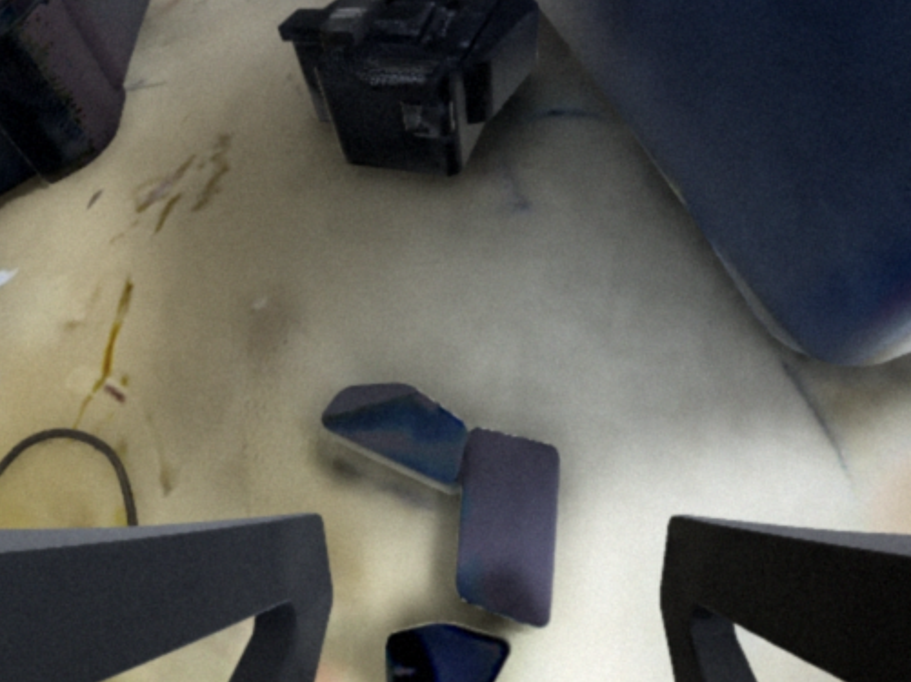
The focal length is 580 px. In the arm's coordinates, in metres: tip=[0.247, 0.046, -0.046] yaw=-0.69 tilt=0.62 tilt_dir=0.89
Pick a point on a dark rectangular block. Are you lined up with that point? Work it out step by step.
Dark rectangular block: pixel (511, 517)
Spot straight below the gripper: (498, 574)
Gap right in the picture ≈ 0.002 m
Gap up in the picture ≈ 0.011 m
Picture right, in the arm's axes = (cos(yaw), sin(yaw)) = (cos(-0.69), sin(-0.69)) = (0.771, -0.637)
Picture up, in the arm's axes = (-sin(yaw), cos(yaw)) = (0.637, 0.771)
Move = gap right · picture right + gap up · picture up = 0.002 · (0.771, -0.637) + 0.011 · (0.637, 0.771) = (0.009, 0.007) m
Goal = tip + move = (0.247, 0.046) + (0.009, 0.007) = (0.256, 0.053) m
Length of the move = √(0.009² + 0.007²) = 0.011 m
Lined up (within 0.02 m)? 0.011 < 0.02, so yes
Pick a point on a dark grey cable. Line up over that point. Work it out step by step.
Dark grey cable: pixel (113, 461)
Spot straight below the gripper: (498, 574)
Gap right in the picture ≈ -0.092 m
Gap up in the picture ≈ 0.021 m
Picture right, in the arm's axes = (cos(yaw), sin(yaw)) = (cos(-0.69), sin(-0.69)) = (0.771, -0.637)
Picture up, in the arm's axes = (-sin(yaw), cos(yaw)) = (0.637, 0.771)
Move = gap right · picture right + gap up · picture up = -0.092 · (0.771, -0.637) + 0.021 · (0.637, 0.771) = (-0.058, 0.075) m
Goal = tip + move = (0.247, 0.046) + (-0.058, 0.075) = (0.189, 0.121) m
Length of the move = √((-0.058)² + 0.075²) = 0.095 m
Already lined up (within 0.02 m)? 0.095 ≥ 0.02, so no
